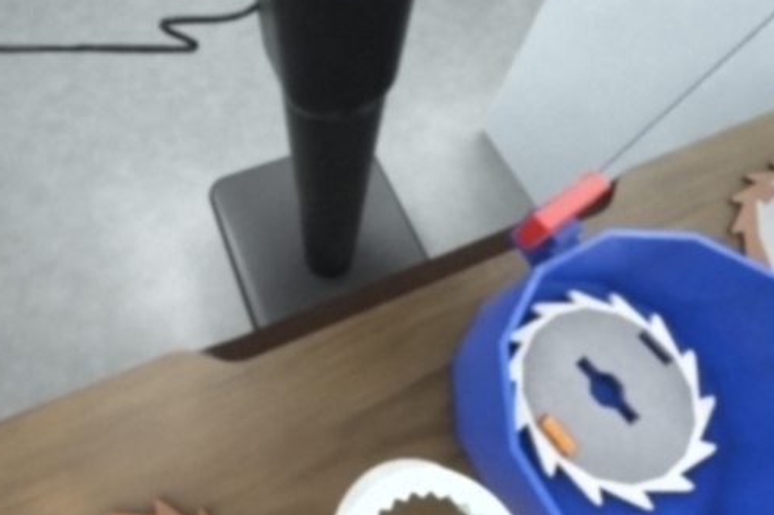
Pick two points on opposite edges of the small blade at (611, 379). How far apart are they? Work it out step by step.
Real span: about 12.4 cm
Edges: (608, 294), (615, 494)
Span in the image = sqrt((615 - 608)^2 + (494 - 294)^2) = 200 px
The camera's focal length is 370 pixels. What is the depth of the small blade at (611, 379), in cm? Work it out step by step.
Distance = focal length * real span / span in the image = 370 * 12.4 / 200 = 22.9 cm
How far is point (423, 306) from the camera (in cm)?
27.5
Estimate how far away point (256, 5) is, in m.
0.325
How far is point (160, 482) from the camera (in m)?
0.235
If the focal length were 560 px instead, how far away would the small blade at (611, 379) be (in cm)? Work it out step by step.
Distance = focal length * real span / span in the image = 560 * 12.4 / 200 = 34.7 cm
